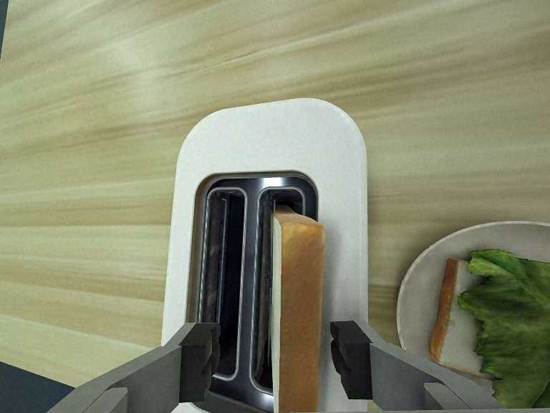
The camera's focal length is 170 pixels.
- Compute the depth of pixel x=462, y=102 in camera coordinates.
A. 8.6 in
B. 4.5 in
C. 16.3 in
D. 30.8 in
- A
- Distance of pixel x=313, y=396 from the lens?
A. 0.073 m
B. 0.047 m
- A
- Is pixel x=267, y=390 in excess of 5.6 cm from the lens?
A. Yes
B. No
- A
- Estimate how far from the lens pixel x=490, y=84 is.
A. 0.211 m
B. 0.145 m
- A
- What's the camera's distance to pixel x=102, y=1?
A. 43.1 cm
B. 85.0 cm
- A
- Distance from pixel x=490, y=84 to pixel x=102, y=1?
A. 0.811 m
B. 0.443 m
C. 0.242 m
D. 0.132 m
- A
